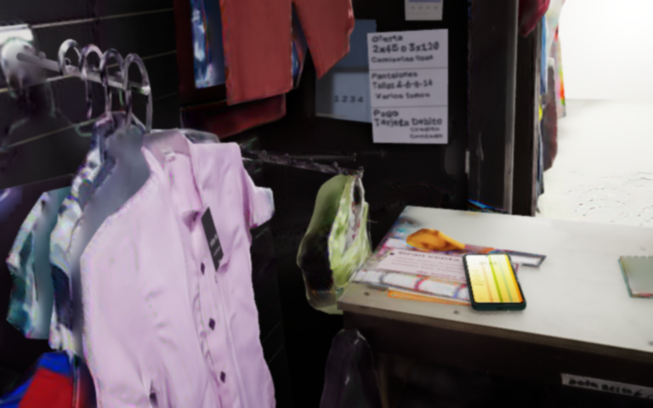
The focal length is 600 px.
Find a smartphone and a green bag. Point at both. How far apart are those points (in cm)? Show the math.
Smartphone: pixel (489, 275), depth ≈ 97.8 cm
Green bag: pixel (339, 246), depth ≈ 103.2 cm
Gap across the image ≈ 24.5 cm
Depth gap = 103.2 - 97.8 = 5.4 cm
Distance = √(gap across the image² + depth gap²) = √(24.5² + 5.4²) = 25.1 cm
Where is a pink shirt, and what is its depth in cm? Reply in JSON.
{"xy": [186, 316], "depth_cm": 75.4}
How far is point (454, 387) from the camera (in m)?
1.133
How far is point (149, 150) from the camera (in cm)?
76.5
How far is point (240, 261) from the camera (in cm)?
102.0
